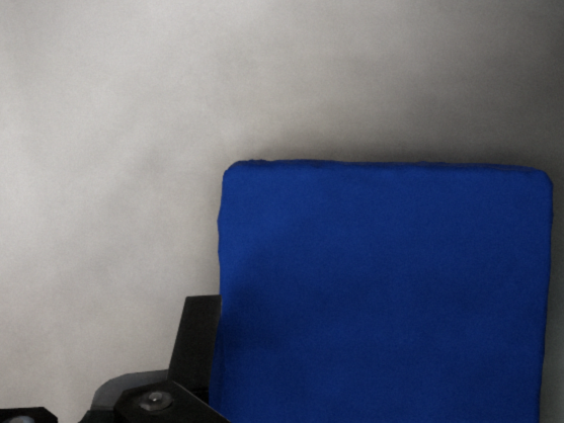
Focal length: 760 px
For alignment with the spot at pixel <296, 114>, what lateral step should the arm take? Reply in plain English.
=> I'd say 27 millimeters left.
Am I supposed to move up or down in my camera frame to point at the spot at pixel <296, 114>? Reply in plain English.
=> Move up in the image.
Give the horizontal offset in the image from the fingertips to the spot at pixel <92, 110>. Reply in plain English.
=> Roughly 76 millimeters left.
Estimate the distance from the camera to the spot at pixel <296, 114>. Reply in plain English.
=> Approximately 185 millimeters.
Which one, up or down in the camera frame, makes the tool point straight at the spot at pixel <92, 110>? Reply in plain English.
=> Up.
